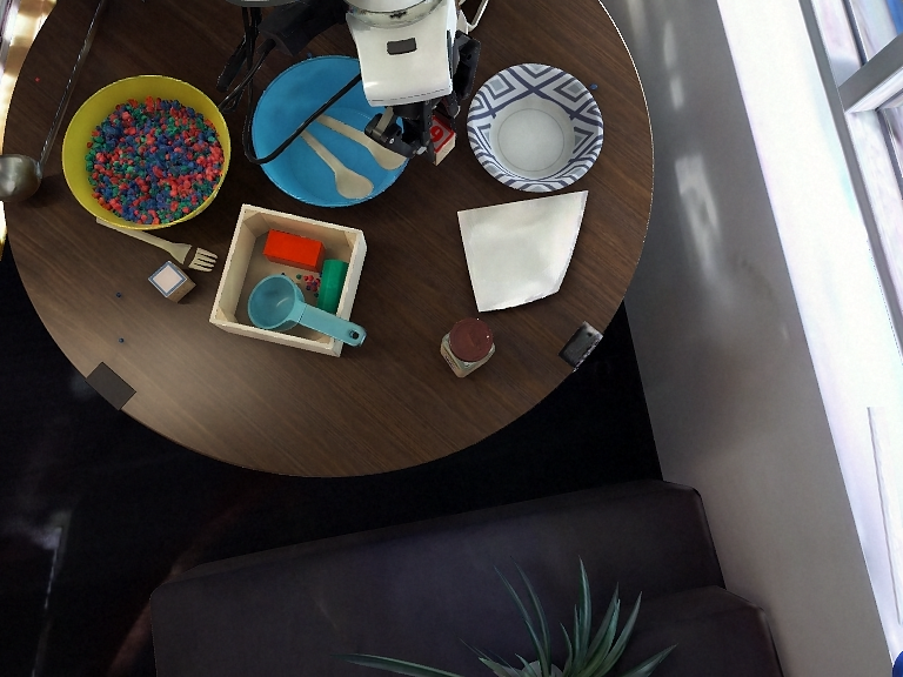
How wide is the yellow bowl at pixel 77,159? [mm]
172 millimetres
60 millimetres of clearance, enough for the white napkin at pixel 517,273?
no
Is the potted plant at pixel 574,663 or is the white napkin at pixel 517,273 the farther one from the camera?
the potted plant
how far the yellow bowl at pixel 77,159 from the potted plant at pixel 574,663
[mm]
1072 millimetres
